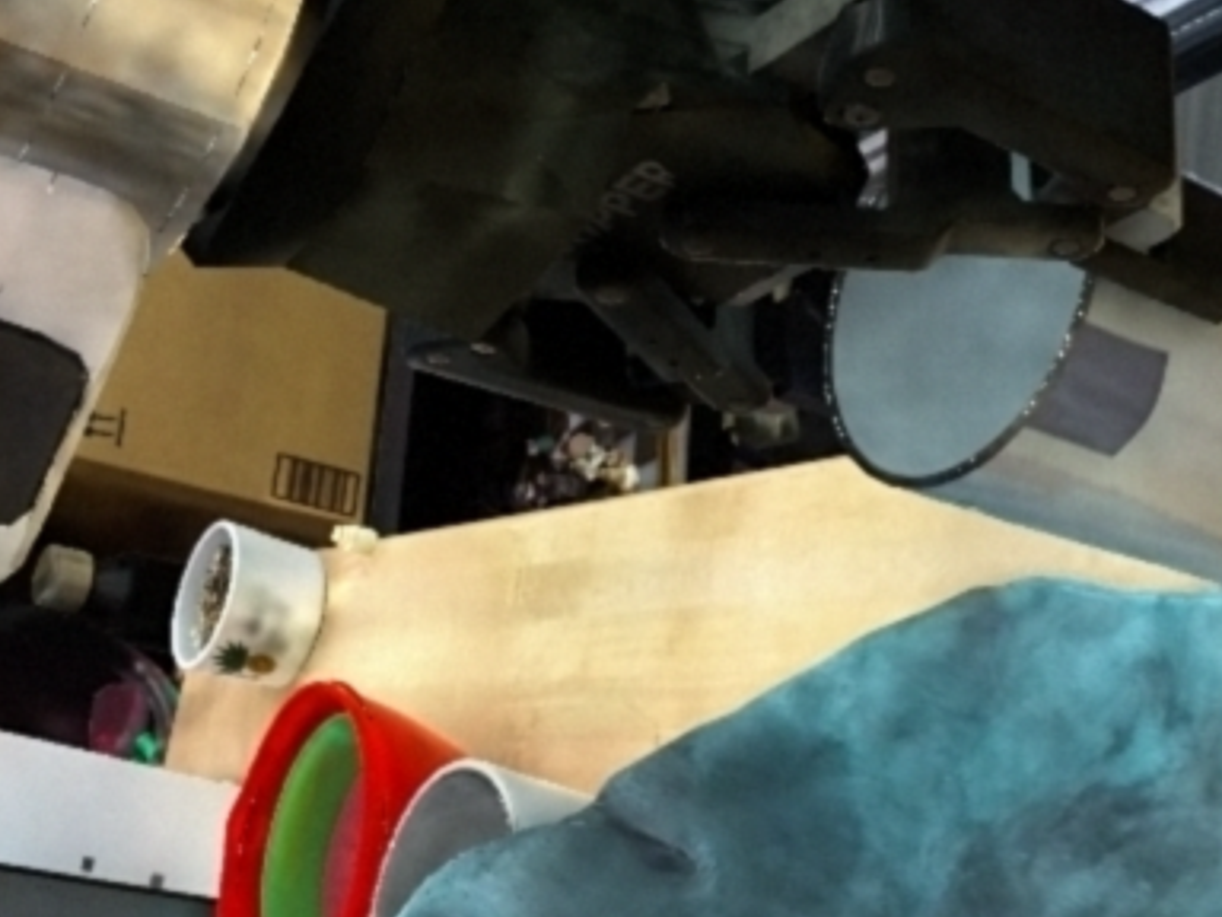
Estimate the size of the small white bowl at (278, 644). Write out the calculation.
True size ≈ 7.7 cm
Opposite edges: (233, 677), (268, 535)
Apparent size = √((268 − 233)² + (677 − 535)²) = 146 px
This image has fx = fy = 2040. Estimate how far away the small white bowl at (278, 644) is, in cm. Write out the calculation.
Distance = focal length × true size / apparent size = 2040 × 7.7 / 146 = 107.6 cm
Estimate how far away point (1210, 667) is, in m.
0.539
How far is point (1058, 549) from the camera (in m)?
0.626
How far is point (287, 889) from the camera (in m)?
0.891
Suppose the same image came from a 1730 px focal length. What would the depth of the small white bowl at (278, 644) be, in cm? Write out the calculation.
Distance = focal length × true size / apparent size = 1730 × 7.7 / 146 = 91.2 cm
